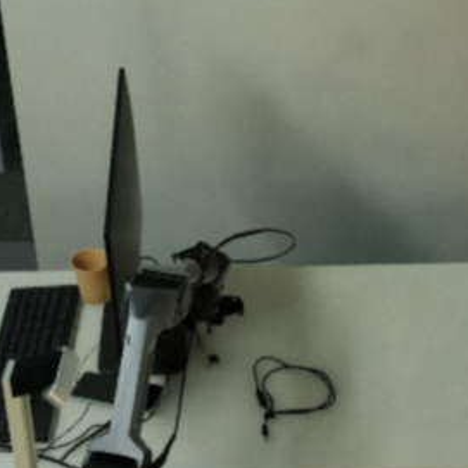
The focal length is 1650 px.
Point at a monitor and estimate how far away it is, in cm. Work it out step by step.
Location: (126, 187)
Opposite edges: (114, 376), (129, 102)
Size in pixels = sqrt((129 - 114)**2 + (376 - 102)**2) = 274 px
Real size ~ 49.7 cm
Distance = focal length * real size / size in pixels = 1650 * 49.7 / 274 = 299.3 cm
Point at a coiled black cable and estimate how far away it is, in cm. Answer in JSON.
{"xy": [294, 411], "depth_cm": 281.4}
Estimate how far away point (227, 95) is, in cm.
350.7
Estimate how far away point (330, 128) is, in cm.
352.2
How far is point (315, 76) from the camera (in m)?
3.456
